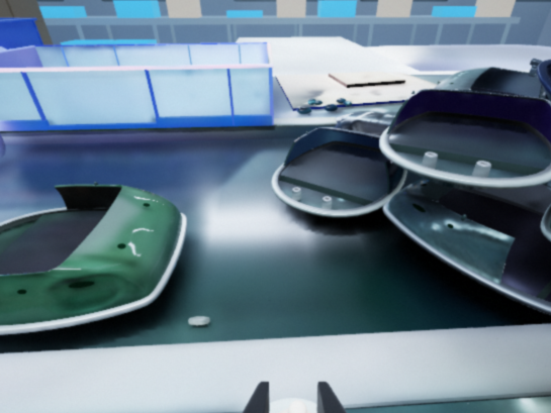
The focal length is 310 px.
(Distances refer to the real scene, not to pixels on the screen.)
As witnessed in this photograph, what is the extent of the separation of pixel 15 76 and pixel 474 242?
2.108ft

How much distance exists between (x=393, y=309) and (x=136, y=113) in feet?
1.602

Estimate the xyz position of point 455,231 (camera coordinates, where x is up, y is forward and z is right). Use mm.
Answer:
(-19, 230, 138)

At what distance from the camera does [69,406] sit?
0.163 metres

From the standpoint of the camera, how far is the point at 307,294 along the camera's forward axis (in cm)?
25.1

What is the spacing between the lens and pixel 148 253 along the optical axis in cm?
22.3

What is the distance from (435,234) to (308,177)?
15.5cm

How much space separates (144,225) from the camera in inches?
9.47

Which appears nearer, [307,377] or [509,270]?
[307,377]

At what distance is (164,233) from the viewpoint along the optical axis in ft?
0.807

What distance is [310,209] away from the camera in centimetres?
29.9

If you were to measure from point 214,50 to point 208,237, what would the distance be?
0.638m

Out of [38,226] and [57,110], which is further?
[57,110]

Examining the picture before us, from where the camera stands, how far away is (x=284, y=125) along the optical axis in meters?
0.535

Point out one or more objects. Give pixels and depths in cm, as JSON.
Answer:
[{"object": "green housing", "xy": [14, 265], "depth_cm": 24.4}, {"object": "rounded housing", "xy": [460, 138], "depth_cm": 27.8}, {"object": "blue parts bin", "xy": [195, 73], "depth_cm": 48.9}]

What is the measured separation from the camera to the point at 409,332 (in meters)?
0.191

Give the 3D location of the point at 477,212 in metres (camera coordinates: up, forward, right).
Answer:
(-0.006, 0.291, 0.197)

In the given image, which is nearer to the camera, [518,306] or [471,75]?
[518,306]
